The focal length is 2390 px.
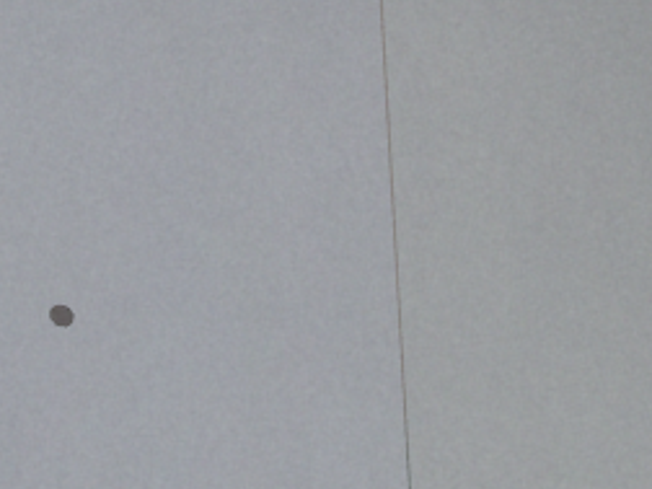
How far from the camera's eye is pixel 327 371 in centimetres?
39.8

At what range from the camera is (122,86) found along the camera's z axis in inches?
15.05

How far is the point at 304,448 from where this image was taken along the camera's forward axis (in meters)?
0.406

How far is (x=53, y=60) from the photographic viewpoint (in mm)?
383

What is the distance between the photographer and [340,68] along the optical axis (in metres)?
0.372

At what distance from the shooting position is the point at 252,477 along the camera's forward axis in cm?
41.1

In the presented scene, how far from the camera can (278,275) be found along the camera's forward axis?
391mm

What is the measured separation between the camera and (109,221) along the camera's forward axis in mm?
394

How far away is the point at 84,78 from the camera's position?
383 millimetres

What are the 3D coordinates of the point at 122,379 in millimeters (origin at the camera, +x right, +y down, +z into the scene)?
(-34, 22, 407)
